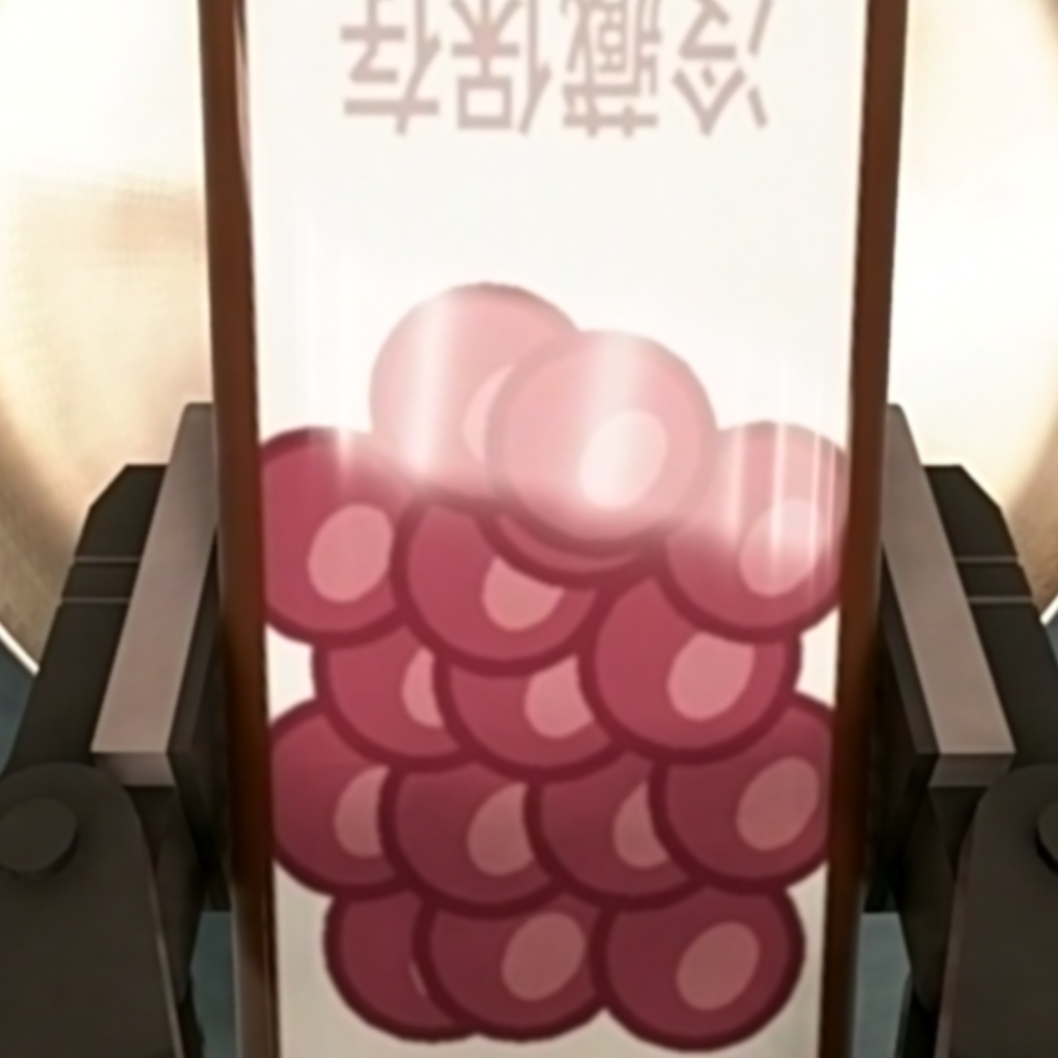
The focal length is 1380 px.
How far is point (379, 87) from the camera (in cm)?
8.9
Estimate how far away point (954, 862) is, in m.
0.09
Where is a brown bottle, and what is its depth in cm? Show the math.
Position in the image: (638, 988)
Edge pixels: (212, 399), (888, 399)
Size in the image = 888 - 212 = 676 px
Real size: about 4.7 cm
Distance from the camera = focal length * real size / size in the image = 1380 * 4.7 / 676 = 9.6 cm
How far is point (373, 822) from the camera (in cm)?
9.8
